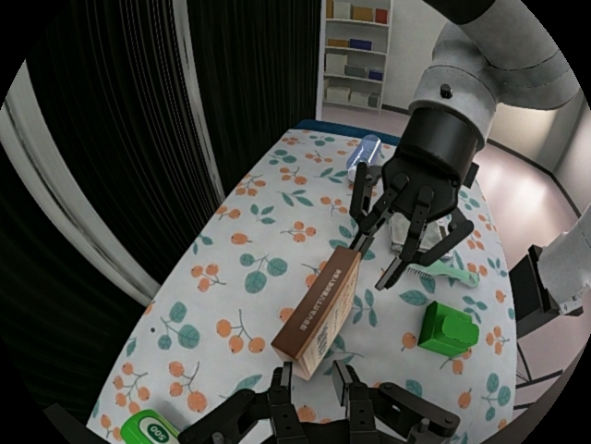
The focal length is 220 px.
Aiming the tool tip at the light green brush without moving forward requires 20.4 centimetres to the right and 6.6 centimetres up.
The remaining forward travel before the fingers are even with the light green brush is 13.6 centimetres.
Checking the spot at (217, 289) against the spot at (340, 293), the one nearer my gripper is the spot at (340, 293).
